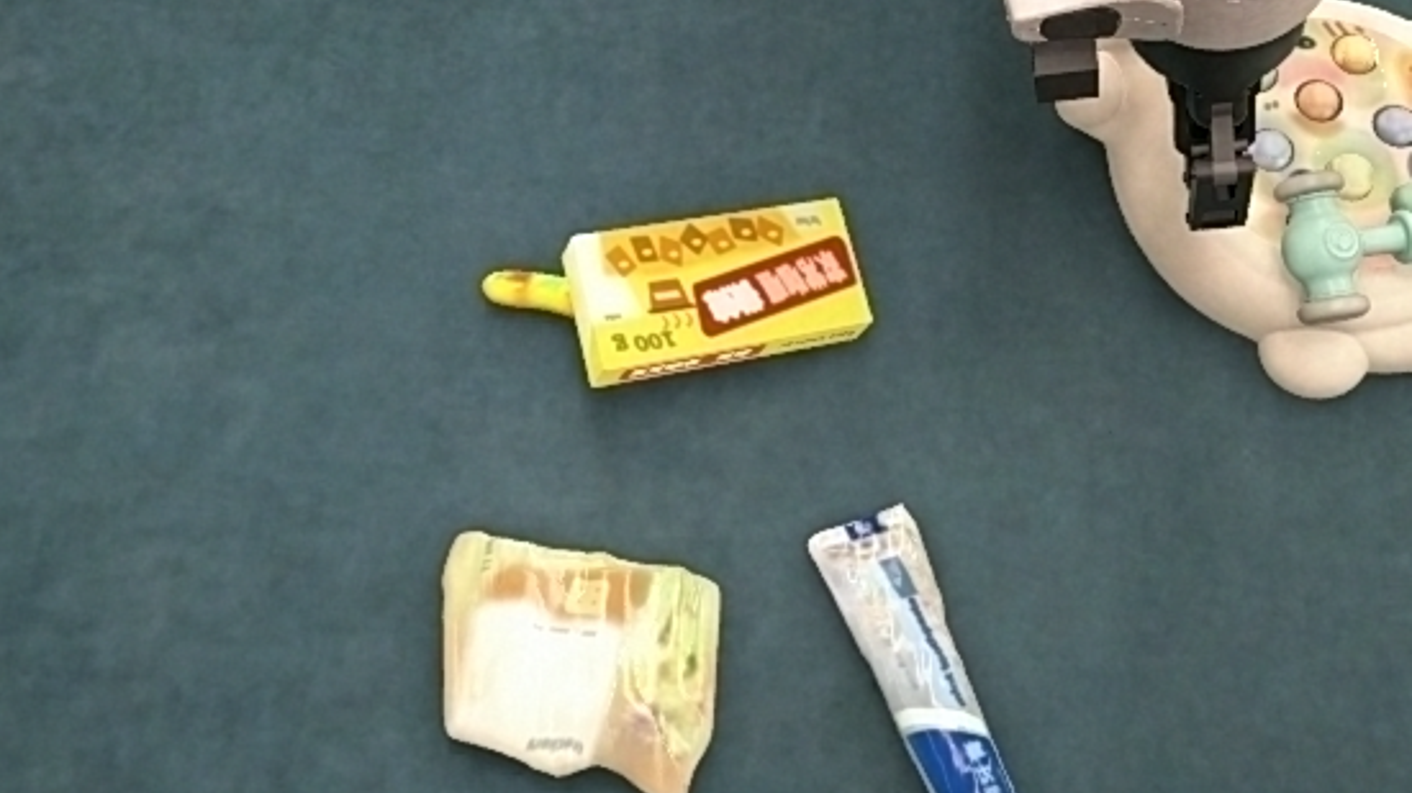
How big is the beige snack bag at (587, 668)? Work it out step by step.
Actual size ≈ 13.1 cm
Endpoints: (444, 641), (713, 693)
Apparent size = sqrt((713 - 444)^2 + (693 - 641)^2) = 274 px
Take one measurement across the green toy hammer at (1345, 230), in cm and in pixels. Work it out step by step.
Actual size ≈ 7.2 cm
Endpoints: (1338, 171), (1357, 317)
Apparent size = sqrt((1357 - 1338)^2 + (317 - 171)^2) = 147 px
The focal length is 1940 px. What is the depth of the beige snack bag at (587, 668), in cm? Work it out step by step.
Distance = focal length * actual size / apparent size = 1940 * 13.1 / 274 = 92.8 cm
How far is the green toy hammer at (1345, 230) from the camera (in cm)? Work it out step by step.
Distance = focal length * actual size / apparent size = 1940 * 7.2 / 147 = 95.0 cm
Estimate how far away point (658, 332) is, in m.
0.95
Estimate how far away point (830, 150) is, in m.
1.05
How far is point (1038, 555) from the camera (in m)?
0.97
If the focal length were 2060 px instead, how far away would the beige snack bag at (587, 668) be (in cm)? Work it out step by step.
Distance = focal length * actual size / apparent size = 2060 * 13.1 / 274 = 98.5 cm
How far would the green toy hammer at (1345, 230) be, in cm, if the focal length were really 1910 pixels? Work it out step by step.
Distance = focal length * actual size / apparent size = 1910 * 7.2 / 147 = 93.6 cm
